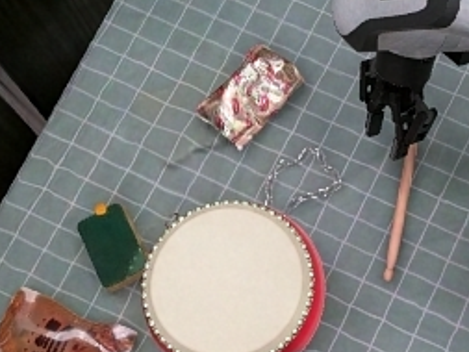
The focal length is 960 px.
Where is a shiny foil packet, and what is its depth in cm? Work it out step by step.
Position in the image: (267, 82)
Opposite edges: (218, 129), (283, 57)
Apparent size = sqrt((283 - 218)^2 + (129 - 57)^2) = 97 px
True size: about 14.4 cm
Depth = focal length * true size / apparent size = 960 * 14.4 / 97 = 142.5 cm
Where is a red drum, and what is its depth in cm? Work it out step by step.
Position in the image: (247, 295)
Opposite edges: (140, 291), (324, 291)
Apparent size = 324 - 140 = 184 px
True size: about 23.5 cm
Depth = focal length * true size / apparent size = 960 * 23.5 / 184 = 122.6 cm
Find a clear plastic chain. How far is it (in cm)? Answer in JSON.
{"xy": [308, 197], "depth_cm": 137.1}
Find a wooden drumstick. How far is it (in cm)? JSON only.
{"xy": [397, 226], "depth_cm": 134.7}
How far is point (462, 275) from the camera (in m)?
1.34
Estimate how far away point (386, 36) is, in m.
1.01
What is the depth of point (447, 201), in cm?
137.4
